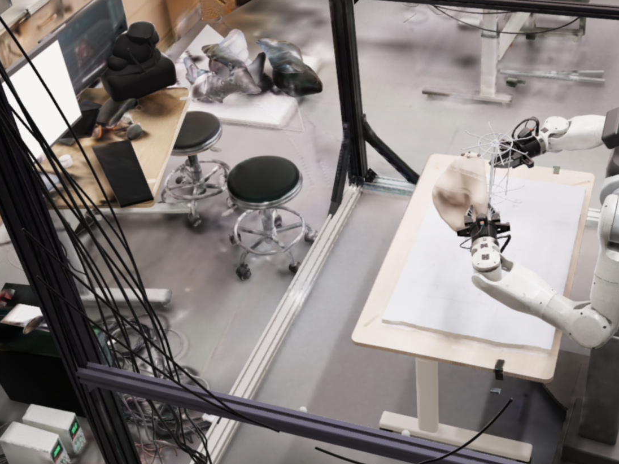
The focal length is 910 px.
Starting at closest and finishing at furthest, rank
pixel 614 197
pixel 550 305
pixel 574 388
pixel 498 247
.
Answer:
1. pixel 614 197
2. pixel 550 305
3. pixel 498 247
4. pixel 574 388

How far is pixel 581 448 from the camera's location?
9.662 ft

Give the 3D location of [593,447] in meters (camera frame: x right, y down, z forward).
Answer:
(0.921, 0.699, 2.943)

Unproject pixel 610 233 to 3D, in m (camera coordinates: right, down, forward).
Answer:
(0.719, 0.005, 2.164)

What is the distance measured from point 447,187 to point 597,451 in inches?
40.48

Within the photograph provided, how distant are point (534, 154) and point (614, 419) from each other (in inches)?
34.25

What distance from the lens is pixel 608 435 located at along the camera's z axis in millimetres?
2912

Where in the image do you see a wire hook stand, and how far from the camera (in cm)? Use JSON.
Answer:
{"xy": [495, 143], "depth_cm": 273.2}

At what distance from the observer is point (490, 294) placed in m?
2.410

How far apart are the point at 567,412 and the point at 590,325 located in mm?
1013

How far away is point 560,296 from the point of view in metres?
2.333

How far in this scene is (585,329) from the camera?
88.70 inches

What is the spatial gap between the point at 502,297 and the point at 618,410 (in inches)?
29.04

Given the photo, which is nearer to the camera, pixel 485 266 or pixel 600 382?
pixel 485 266

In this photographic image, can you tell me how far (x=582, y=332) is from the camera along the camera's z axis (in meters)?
2.259

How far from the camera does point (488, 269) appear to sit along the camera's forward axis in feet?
7.877

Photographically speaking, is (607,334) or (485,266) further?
(485,266)

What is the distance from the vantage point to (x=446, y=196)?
268.1 cm
